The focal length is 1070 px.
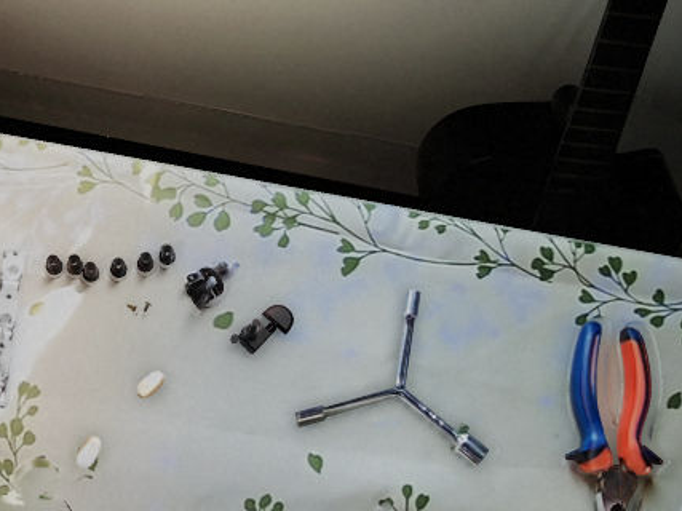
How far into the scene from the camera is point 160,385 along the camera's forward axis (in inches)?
27.07

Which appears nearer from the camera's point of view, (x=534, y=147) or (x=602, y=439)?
(x=602, y=439)

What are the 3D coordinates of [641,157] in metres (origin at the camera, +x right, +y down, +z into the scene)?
(0.311, -0.102, 1.119)

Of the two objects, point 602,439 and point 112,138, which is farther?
point 112,138

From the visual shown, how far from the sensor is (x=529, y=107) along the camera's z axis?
1.070 metres

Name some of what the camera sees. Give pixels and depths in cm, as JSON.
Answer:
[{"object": "silver tuner plate", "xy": [2, 299], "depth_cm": 69.4}, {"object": "black tuning peg", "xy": [198, 291], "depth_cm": 70.8}, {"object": "white tuner button", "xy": [91, 454], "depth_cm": 66.5}]

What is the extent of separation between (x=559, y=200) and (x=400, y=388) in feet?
1.334

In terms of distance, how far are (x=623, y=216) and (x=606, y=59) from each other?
0.200 metres

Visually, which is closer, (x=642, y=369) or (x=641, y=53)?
(x=642, y=369)

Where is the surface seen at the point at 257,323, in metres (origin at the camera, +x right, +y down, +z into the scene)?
(-0.053, 0.043, 0.685)

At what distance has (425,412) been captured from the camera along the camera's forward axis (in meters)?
0.711

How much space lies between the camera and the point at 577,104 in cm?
96.9

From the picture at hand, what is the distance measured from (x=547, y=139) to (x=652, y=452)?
1.290 ft

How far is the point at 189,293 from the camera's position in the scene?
2.341 feet

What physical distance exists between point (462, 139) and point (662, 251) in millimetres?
249

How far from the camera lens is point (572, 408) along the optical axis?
2.399 ft

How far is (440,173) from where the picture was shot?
1.049m

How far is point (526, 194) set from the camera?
3.453 ft
